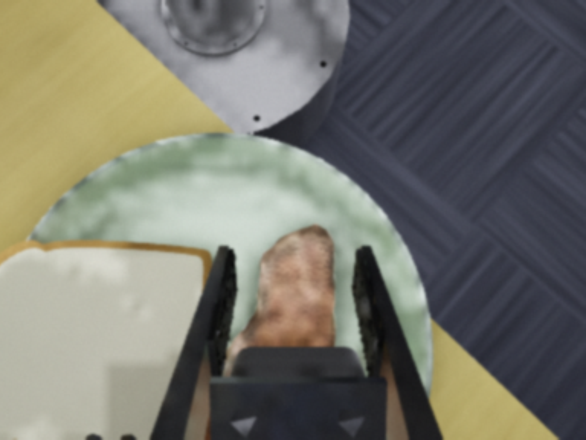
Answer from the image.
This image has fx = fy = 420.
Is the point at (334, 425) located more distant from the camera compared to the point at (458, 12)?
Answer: No.
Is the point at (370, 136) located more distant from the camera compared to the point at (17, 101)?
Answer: Yes.
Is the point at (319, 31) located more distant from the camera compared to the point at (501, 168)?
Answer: No.
